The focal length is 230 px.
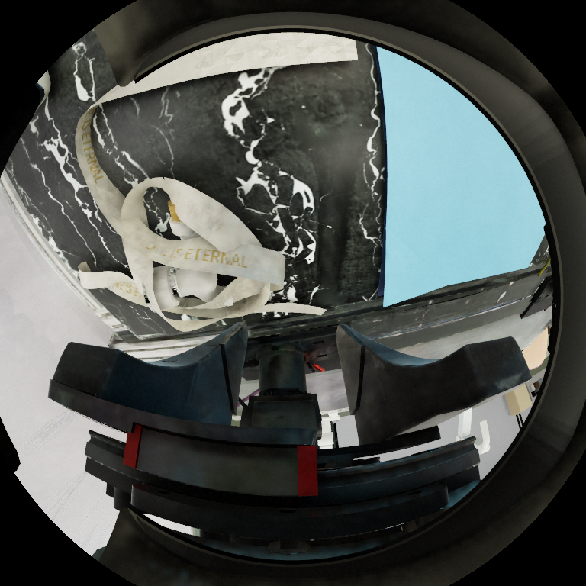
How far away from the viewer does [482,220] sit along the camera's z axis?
158mm

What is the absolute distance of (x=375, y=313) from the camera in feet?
0.902

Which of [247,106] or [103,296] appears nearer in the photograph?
[247,106]

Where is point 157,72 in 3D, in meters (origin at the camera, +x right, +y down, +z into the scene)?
(-0.081, -0.132, 0.072)

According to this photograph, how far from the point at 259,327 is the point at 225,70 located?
272 millimetres

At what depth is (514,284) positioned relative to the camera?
0.250 metres

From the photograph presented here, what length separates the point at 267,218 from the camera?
0.167 m

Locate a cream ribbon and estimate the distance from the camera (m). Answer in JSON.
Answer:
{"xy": [234, 242], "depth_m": 0.151}

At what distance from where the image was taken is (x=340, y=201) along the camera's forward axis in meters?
0.159

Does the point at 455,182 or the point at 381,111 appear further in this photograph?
the point at 455,182

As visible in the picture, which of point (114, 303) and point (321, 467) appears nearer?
point (321, 467)

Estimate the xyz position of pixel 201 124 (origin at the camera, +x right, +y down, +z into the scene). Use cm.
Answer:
(-5.8, -10.6, 10.9)

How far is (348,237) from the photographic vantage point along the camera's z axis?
0.184 metres

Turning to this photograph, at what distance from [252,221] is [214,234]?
3.9 centimetres

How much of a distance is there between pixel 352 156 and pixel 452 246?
5.25 inches

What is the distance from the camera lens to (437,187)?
0.139 m

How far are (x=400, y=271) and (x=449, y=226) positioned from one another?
65 millimetres

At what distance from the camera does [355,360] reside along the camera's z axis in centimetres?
10.9
